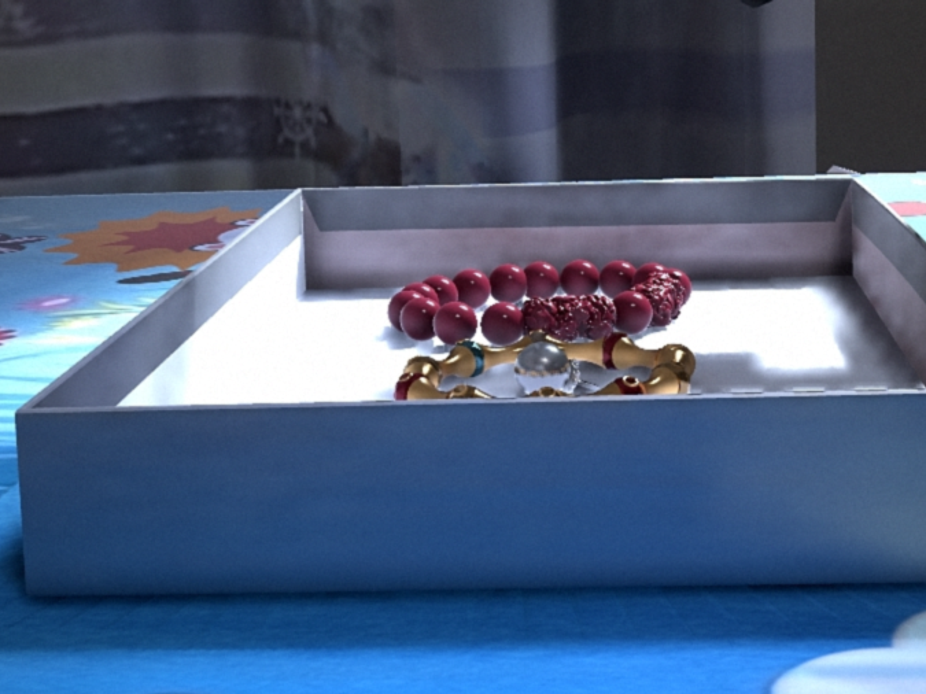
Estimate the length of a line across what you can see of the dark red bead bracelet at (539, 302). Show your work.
Actual size ≈ 8.7 cm
Endpoints: (386, 312), (691, 293)
Apparent size = √((691 − 386)² + (312 − 293)²) = 306 px
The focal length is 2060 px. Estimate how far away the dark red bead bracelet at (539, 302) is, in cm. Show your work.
Depth = focal length × actual size / apparent size = 2060 × 8.7 / 306 = 58.6 cm
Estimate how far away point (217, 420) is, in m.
0.356
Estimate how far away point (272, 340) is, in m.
0.575
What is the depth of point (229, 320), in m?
0.534
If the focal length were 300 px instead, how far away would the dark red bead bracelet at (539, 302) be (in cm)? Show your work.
Depth = focal length × actual size / apparent size = 300 × 8.7 / 306 = 8.5 cm
